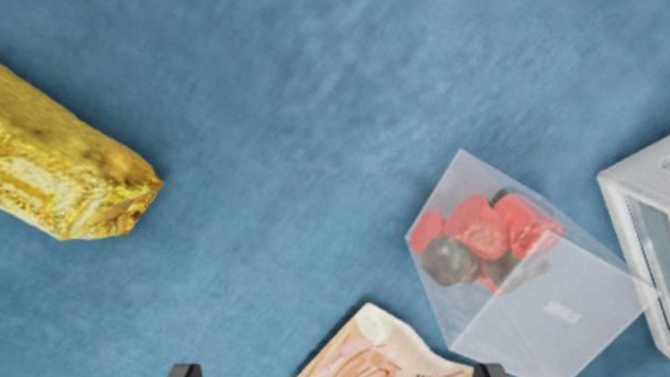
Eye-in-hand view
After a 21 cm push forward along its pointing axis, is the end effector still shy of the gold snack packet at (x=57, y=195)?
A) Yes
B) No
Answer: B
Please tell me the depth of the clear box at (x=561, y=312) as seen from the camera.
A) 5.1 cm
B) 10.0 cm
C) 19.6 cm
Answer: C
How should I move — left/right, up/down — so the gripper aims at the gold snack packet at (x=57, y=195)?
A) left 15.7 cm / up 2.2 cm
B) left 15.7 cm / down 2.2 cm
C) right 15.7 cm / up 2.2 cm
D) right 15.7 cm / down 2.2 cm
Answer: A
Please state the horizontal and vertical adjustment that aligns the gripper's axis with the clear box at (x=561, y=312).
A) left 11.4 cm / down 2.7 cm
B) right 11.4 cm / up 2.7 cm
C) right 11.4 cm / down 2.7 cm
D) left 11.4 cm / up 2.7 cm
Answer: C
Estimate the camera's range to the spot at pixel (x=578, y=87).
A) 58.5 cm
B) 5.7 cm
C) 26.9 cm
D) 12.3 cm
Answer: C
